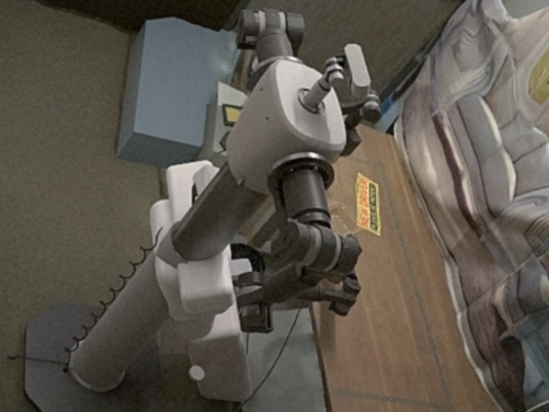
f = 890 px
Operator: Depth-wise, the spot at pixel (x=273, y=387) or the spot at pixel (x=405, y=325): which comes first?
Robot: the spot at pixel (x=405, y=325)
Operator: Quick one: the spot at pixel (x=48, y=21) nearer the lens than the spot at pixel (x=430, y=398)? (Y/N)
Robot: N
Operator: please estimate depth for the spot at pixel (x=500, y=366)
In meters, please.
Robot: 2.95 meters
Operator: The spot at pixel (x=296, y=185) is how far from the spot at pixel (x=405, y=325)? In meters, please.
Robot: 0.98 meters
